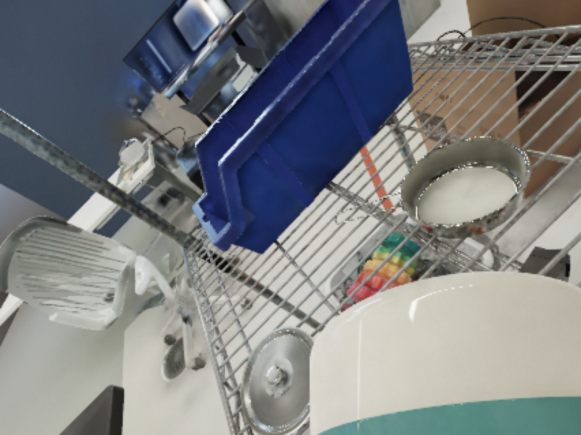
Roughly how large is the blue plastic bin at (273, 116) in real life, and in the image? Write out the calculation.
Real size ≈ 34.3 cm
Opposite edges: (203, 228), (400, 11)
Apparent size = √((400 − 203)² + (228 − 11)²) = 293 px
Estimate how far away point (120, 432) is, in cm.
33.4
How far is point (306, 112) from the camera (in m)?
0.317
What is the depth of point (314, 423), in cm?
10.2
